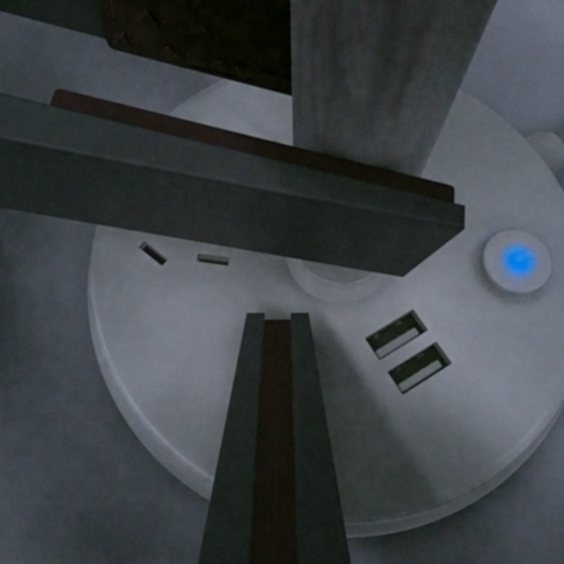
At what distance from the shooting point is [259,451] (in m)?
0.076

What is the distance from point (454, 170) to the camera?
0.137 meters

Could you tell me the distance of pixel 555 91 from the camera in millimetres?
182

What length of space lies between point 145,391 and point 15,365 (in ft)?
0.175

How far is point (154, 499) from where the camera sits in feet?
0.454

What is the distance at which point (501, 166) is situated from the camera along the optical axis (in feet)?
0.450

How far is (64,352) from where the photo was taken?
151 mm

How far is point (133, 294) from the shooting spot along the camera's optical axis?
0.125m

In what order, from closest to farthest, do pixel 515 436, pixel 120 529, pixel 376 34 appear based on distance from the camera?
1. pixel 376 34
2. pixel 515 436
3. pixel 120 529

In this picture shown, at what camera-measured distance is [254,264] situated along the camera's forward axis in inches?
5.03

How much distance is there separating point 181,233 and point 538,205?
0.296 feet

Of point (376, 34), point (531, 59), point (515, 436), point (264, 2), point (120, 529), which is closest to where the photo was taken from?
point (376, 34)

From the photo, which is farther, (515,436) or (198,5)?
(515,436)

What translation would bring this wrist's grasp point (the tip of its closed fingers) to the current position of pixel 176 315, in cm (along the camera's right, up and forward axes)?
(-2.2, 0.8, 1.1)

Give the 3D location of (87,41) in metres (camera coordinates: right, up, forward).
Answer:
(-0.065, 0.081, 0.189)

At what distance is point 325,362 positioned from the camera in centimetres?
12.0

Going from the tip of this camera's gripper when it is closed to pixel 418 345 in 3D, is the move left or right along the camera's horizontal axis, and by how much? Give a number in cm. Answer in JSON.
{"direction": "right", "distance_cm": 3.0}

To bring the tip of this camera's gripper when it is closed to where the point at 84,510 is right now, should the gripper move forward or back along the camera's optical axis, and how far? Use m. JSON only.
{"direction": "forward", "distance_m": 0.025}

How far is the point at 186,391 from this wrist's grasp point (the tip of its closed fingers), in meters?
0.021

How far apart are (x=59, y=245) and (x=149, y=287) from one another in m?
0.052

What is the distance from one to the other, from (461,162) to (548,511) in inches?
3.44

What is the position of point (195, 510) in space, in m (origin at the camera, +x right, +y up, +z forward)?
(-0.021, -0.056, 0.137)

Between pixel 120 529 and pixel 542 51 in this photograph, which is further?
pixel 542 51

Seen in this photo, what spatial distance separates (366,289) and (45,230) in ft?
0.320

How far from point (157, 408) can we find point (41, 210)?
5.1cm

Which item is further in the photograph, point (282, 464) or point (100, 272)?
point (100, 272)

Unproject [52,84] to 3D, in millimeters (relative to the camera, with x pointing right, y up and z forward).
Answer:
(-74, 64, 183)
